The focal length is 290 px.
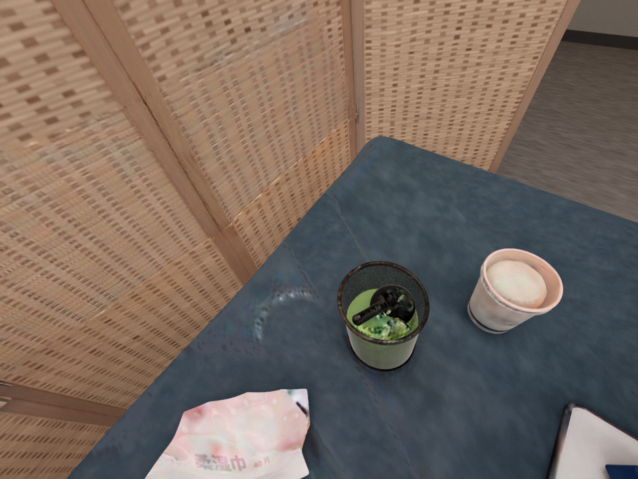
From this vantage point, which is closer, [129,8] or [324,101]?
[129,8]

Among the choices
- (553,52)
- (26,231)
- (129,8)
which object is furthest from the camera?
(553,52)

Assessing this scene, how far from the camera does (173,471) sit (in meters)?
0.28

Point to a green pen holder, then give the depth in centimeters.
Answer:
(372,352), 30.2 centimeters

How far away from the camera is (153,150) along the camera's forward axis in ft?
1.45

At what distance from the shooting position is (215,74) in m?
0.47

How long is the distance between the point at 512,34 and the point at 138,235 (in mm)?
934

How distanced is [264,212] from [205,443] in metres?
0.51

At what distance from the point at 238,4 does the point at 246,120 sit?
0.17 metres

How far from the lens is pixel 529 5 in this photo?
644mm

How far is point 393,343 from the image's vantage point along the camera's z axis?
269 millimetres

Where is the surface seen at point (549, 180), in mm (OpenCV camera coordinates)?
(1191, -303, 1492)

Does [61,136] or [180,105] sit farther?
[180,105]

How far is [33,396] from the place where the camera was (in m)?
0.59

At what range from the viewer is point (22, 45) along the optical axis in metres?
0.30

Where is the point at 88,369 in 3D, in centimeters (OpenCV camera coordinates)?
(-51.5, 29.0, 64.5)

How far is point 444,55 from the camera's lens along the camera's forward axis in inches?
28.25

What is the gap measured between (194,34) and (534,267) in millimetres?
540
